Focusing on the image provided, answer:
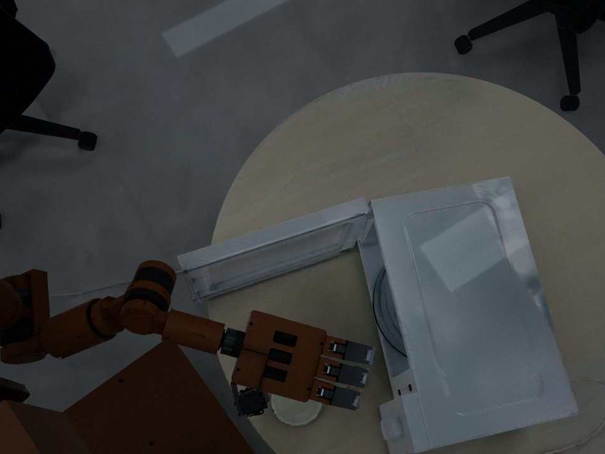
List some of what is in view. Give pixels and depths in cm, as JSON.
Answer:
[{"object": "white microwave oven", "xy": [459, 299], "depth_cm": 129.8}, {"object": "microwave power cord", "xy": [592, 379], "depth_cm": 136.4}]

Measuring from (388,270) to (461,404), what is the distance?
0.260 metres

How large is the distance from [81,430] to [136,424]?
5.24 inches

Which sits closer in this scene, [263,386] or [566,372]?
[263,386]

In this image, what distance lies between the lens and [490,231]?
1.340m

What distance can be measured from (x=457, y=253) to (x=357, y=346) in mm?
272

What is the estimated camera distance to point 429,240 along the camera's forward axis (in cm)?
132.8

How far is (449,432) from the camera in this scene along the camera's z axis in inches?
48.36

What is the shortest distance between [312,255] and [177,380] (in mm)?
608

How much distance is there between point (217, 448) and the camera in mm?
1851

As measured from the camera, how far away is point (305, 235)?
133.4 centimetres

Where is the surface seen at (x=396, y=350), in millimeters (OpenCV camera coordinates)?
(189, 248, 1472)

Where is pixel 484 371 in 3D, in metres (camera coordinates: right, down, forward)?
(0.315, 0.250, 1.263)

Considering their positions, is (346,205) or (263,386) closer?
(263,386)

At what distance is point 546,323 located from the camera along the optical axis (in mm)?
1293

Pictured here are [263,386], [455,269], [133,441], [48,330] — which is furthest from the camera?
[133,441]

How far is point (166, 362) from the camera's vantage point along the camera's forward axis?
1.906 meters

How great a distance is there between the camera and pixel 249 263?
1.426m
